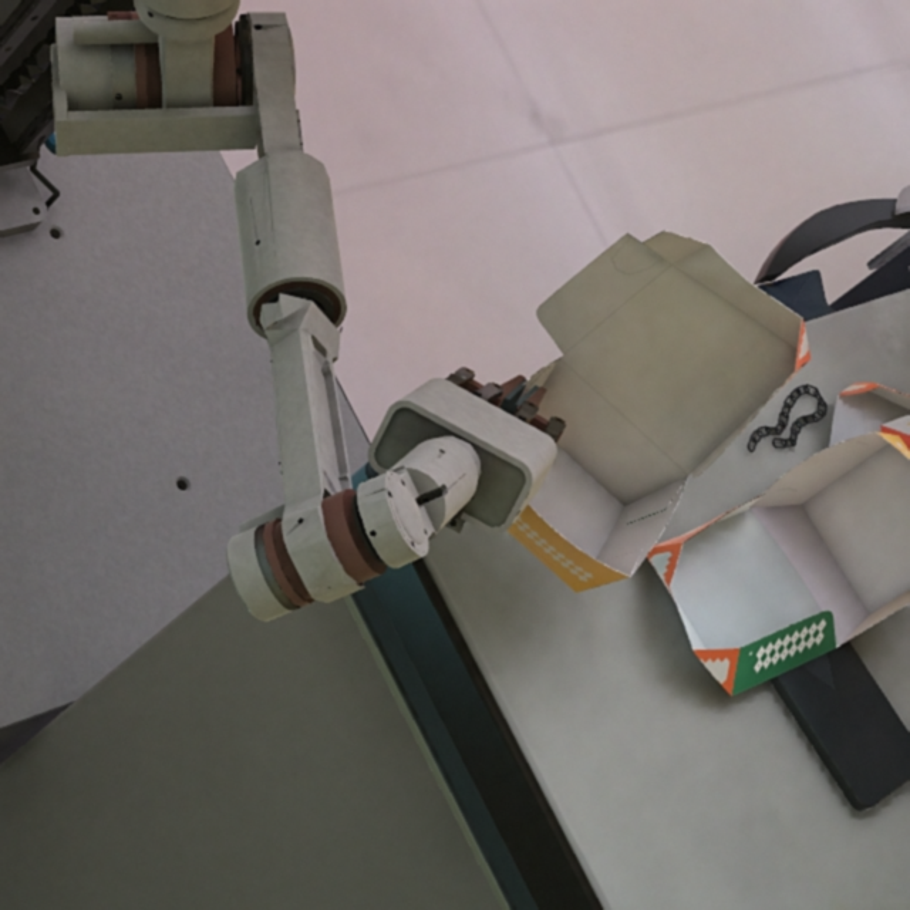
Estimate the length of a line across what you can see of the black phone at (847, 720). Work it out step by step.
True size ≈ 9.7 cm
Edges: (809, 661), (894, 790)
Size in the image = √((894 - 809)² + (790 - 661)²) = 154 px
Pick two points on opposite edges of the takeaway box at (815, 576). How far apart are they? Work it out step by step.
True size ≈ 11.0 cm
Edges: (766, 490), (851, 638)
Size in the image = √((851 - 766)² + (638 - 490)²) = 171 px
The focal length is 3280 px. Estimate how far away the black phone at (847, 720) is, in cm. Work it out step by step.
Depth = focal length × true size / size in the image = 3280 × 9.7 / 154 = 206.6 cm
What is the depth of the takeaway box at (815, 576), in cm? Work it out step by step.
Depth = focal length × true size / size in the image = 3280 × 11.0 / 171 = 211.0 cm
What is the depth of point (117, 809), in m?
2.245
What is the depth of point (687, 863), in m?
1.969
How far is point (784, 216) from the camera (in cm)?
358.4
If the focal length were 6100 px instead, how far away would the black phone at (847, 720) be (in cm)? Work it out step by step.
Depth = focal length × true size / size in the image = 6100 × 9.7 / 154 = 384.2 cm
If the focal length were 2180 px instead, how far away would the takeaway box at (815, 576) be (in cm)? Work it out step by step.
Depth = focal length × true size / size in the image = 2180 × 11.0 / 171 = 140.2 cm
